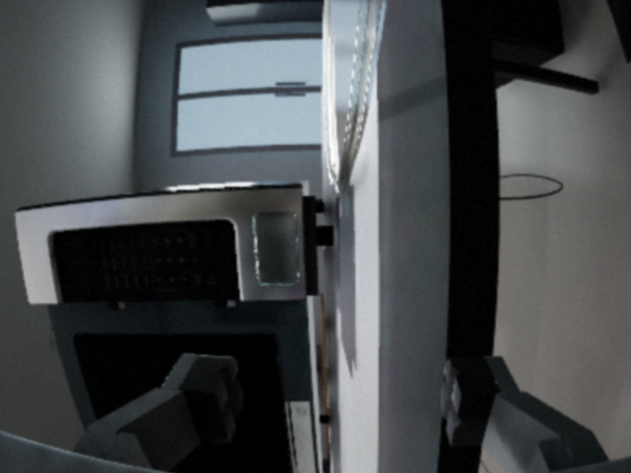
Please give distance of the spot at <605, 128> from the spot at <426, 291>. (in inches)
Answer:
42.6 inches
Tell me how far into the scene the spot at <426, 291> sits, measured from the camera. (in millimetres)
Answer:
129 millimetres
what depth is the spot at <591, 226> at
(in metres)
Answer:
0.935 metres
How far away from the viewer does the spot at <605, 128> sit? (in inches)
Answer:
33.5 inches
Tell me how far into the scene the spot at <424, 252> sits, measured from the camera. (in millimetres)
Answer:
128 millimetres
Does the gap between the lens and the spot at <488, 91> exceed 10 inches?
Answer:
no
